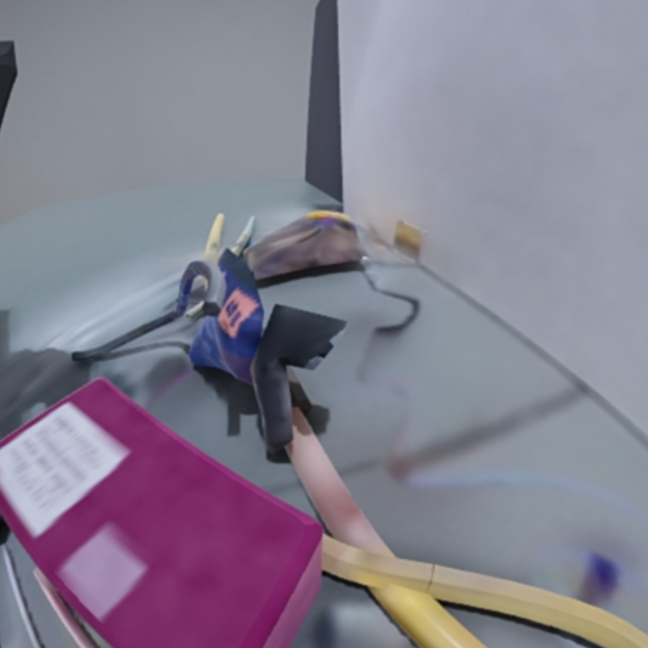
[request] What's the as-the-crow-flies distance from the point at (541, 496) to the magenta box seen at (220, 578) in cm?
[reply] approx. 11.5 centimetres
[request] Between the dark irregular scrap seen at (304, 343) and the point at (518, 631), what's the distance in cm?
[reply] approx. 10.8 centimetres
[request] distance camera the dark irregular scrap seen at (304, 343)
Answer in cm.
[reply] approx. 10.6 centimetres
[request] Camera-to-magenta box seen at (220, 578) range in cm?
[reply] approx. 5.3 centimetres
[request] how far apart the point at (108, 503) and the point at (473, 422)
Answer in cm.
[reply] approx. 14.1 centimetres
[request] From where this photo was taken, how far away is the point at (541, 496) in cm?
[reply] approx. 10.6 centimetres
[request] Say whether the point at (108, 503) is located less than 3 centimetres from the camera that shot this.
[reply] no
